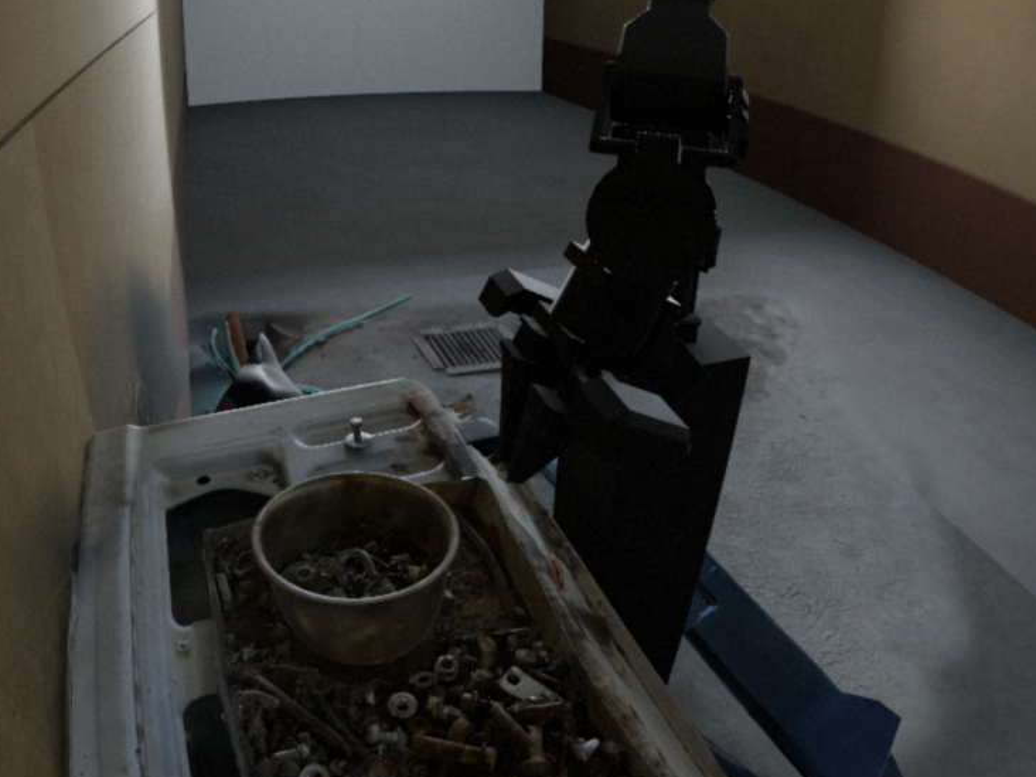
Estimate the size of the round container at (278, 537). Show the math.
Actual span ≈ 13.2 cm
Edge pixels: (250, 533), (444, 592)
Apparent span = √((444 − 250)² + (592 − 533)²) = 203 px
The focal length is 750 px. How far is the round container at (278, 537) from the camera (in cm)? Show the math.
Distance = focal length × actual span / apparent span = 750 × 13.2 / 203 = 48.8 cm
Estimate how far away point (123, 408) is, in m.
1.039
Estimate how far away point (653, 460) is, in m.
0.375
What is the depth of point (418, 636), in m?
0.478
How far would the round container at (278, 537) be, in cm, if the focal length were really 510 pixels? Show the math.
Distance = focal length × actual span / apparent span = 510 × 13.2 / 203 = 33.2 cm
